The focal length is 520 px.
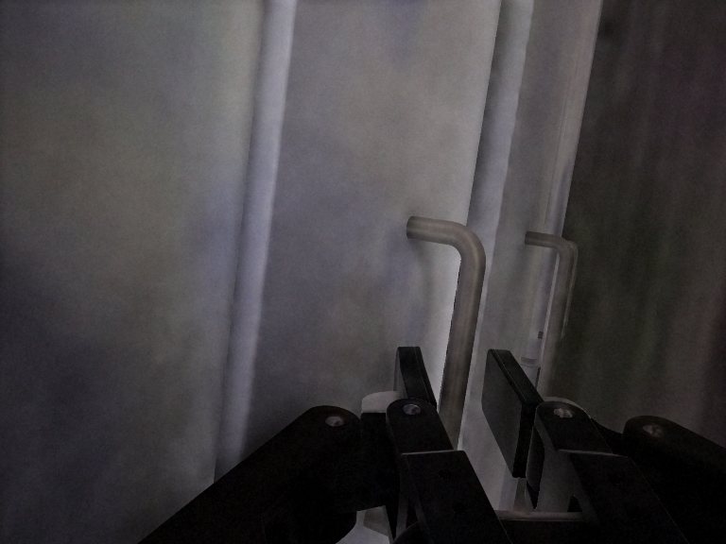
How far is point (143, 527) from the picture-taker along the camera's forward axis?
0.310ft

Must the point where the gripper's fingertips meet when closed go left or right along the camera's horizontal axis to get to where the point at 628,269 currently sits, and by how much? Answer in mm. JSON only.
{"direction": "right", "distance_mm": 314}

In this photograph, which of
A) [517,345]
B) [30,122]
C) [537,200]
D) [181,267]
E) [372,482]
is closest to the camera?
[30,122]

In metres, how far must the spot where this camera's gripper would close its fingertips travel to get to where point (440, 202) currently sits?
0.063

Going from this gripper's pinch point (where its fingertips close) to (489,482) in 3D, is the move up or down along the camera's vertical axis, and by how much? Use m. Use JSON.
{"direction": "down", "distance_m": 0.097}

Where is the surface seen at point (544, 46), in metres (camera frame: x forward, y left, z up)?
(0.248, -0.087, 0.108)

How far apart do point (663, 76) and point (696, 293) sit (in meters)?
0.271

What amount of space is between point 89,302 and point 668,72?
2.444 ft

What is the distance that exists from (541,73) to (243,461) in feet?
0.749

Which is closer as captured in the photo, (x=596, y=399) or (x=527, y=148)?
(x=527, y=148)

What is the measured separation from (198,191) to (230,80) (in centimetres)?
2.1

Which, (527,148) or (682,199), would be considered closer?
(527,148)

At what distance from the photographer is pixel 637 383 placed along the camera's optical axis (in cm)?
66.7

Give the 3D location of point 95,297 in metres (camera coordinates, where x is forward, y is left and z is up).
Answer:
(0.078, 0.040, -0.004)

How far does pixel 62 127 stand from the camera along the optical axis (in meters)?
0.069

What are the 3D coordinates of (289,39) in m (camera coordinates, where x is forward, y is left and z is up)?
(0.098, 0.014, 0.044)

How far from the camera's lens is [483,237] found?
226mm

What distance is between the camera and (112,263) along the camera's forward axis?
0.260ft

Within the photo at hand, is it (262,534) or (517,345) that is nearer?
(262,534)

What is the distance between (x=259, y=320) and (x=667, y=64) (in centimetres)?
71.8

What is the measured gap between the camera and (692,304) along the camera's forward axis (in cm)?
63.7

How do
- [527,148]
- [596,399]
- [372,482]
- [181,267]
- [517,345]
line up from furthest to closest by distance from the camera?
[596,399]
[517,345]
[527,148]
[372,482]
[181,267]

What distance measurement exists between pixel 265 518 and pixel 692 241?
2.278 feet

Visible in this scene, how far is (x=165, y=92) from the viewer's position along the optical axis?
0.083m

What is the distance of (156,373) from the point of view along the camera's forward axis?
0.298 ft

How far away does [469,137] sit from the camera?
208mm

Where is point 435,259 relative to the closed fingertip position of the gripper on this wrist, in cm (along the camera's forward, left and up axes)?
(2.7, 0.1, 3.9)
